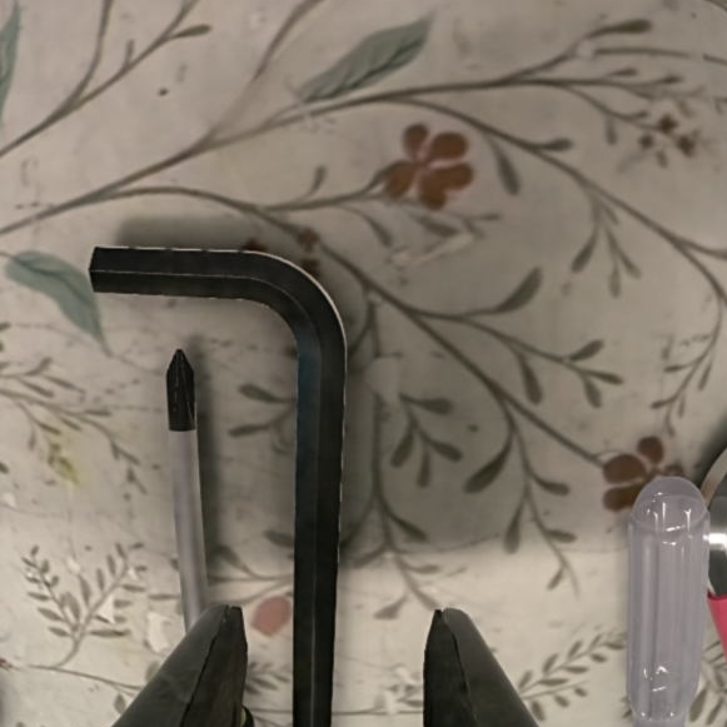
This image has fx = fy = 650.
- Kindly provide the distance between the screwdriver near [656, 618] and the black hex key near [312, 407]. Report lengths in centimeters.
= 7.9
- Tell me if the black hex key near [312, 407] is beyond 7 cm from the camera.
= Yes
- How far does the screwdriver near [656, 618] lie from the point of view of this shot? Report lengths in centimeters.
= 11.4
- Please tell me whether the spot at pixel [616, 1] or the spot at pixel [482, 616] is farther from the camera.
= spot at pixel [482, 616]
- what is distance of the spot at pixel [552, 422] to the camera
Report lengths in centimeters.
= 12.2
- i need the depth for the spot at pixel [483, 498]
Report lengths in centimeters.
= 12.5
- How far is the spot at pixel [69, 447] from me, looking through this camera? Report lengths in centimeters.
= 12.2
